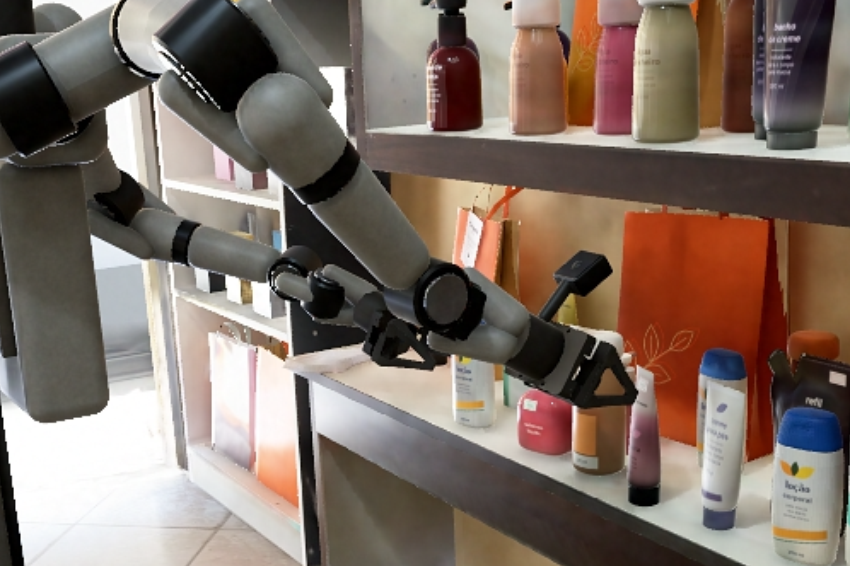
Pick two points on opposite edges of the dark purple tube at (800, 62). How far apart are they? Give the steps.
Real size ≈ 5.5 cm
Edge pixels: (764, 62), (829, 63)
Size in pixels = √((829 - 764)² + (63 - 62)²) = 65 px
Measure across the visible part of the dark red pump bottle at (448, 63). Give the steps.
Real size ≈ 6.2 cm
Edge pixels: (428, 63), (479, 63)
Size in pixels = 479 - 428 = 51 px
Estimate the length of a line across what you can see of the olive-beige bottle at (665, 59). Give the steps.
Real size ≈ 5.9 cm
Edge pixels: (635, 59), (697, 59)
Size in pixels = 697 - 635 = 62 px
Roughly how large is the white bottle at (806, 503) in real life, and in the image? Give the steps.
Real size ≈ 14.4 cm
Edge pixels: (804, 564), (810, 407)
Size in pixels = √((810 - 804)² + (564 - 407)²) = 157 px
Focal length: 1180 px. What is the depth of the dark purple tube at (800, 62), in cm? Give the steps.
Distance from the camera = focal length × real size / size in pixels = 1180 × 5.5 / 65 = 99.8 cm
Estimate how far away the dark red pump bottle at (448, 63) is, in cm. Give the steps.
Distance from the camera = focal length × real size / size in pixels = 1180 × 6.2 / 51 = 143.5 cm
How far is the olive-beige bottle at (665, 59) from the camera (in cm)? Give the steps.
Distance from the camera = focal length × real size / size in pixels = 1180 × 5.9 / 62 = 112.3 cm
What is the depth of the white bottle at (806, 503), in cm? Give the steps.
Distance from the camera = focal length × real size / size in pixels = 1180 × 14.4 / 157 = 108.2 cm
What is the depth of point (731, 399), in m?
1.134
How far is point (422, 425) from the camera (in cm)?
156.9
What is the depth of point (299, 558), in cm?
222.8
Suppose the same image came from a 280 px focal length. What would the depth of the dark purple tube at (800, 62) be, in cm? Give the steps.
Distance from the camera = focal length × real size / size in pixels = 280 × 5.5 / 65 = 23.7 cm
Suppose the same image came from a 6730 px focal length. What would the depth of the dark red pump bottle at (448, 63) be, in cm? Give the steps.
Distance from the camera = focal length × real size / size in pixels = 6730 × 6.2 / 51 = 818.2 cm
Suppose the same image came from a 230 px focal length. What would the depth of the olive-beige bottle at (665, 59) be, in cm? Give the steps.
Distance from the camera = focal length × real size / size in pixels = 230 × 5.9 / 62 = 21.9 cm
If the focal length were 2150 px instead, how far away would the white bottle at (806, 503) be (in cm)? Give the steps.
Distance from the camera = focal length × real size / size in pixels = 2150 × 14.4 / 157 = 197.2 cm
